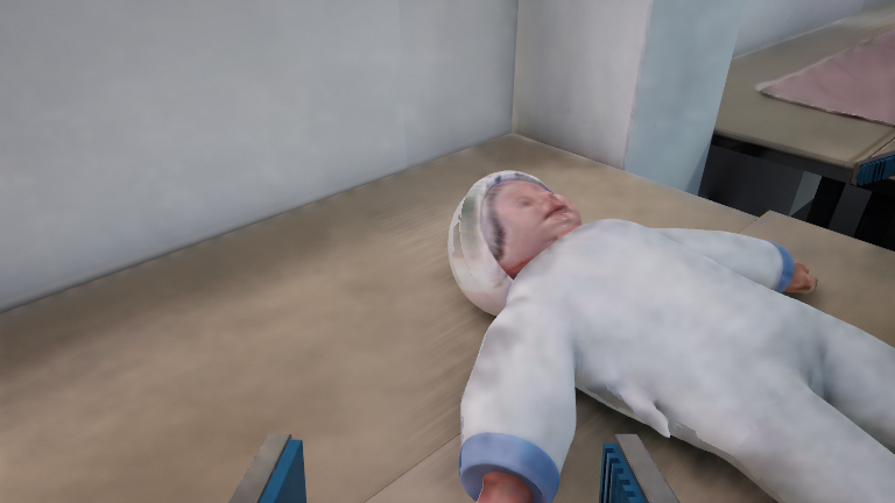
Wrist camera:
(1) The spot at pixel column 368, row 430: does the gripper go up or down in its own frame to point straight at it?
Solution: Down.
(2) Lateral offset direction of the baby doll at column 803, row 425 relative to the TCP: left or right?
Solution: Right.
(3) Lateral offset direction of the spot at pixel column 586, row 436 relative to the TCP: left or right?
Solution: Right.
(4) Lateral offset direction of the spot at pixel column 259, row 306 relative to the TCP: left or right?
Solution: Left.
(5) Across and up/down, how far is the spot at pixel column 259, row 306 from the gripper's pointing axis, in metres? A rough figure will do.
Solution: 0.18 metres to the left, 0.09 metres down.
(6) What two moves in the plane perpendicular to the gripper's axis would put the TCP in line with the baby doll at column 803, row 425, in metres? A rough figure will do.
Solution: 0.19 metres to the right, 0.07 metres down.
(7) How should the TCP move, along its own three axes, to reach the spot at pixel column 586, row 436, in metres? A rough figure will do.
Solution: 0.10 metres to the right, 0.14 metres down, 0.24 metres forward.
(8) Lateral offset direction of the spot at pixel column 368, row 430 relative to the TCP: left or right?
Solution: Left.
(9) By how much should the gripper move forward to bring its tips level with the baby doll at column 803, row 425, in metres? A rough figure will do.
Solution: 0.15 metres.
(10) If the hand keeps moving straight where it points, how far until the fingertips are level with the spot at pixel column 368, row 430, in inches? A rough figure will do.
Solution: 10 inches.
